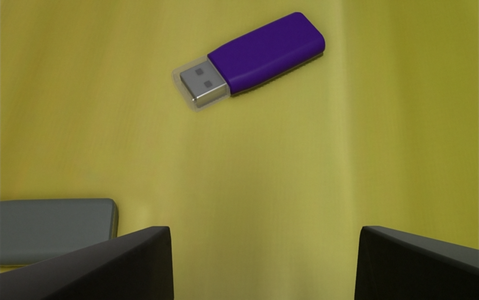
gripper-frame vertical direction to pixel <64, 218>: down
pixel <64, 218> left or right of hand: left
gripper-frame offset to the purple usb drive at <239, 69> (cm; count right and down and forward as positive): (-0.4, -1.2, 10.2)
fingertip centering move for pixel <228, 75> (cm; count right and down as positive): (-0.7, -1.1)
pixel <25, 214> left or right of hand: left
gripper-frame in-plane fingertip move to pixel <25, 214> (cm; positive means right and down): (-6.3, 2.1)
